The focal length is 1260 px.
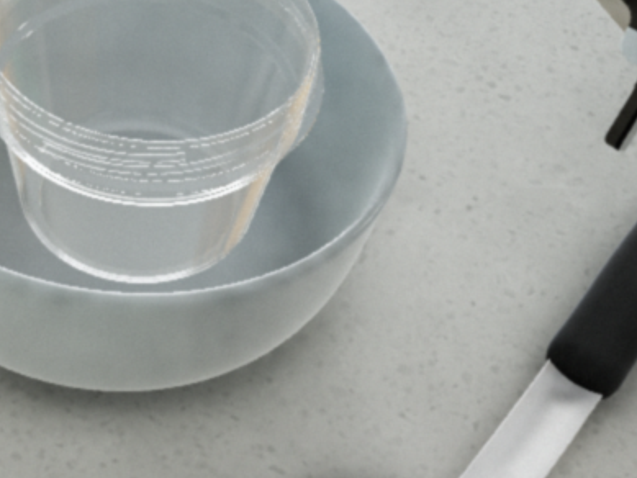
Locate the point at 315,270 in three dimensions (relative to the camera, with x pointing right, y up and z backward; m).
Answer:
(-0.001, -0.009, -0.354)

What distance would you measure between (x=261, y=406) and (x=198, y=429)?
0.022 m

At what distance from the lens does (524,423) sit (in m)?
0.405

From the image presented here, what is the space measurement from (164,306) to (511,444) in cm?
12.8

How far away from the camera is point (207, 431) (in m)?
0.388

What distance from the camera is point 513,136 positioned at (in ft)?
1.662

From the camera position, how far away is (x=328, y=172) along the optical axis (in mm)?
445

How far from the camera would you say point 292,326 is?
380 mm

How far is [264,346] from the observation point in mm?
378

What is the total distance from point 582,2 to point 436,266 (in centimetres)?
18.8

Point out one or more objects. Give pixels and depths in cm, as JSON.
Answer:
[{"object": "clear plastic container", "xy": [159, 102], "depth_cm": 45.7}]

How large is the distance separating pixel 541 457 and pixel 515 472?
1.0 cm

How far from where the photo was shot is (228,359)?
0.371 m

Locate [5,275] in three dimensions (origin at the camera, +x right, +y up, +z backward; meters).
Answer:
(-0.082, -0.010, -0.328)

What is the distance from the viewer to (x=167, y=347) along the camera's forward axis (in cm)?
35.1
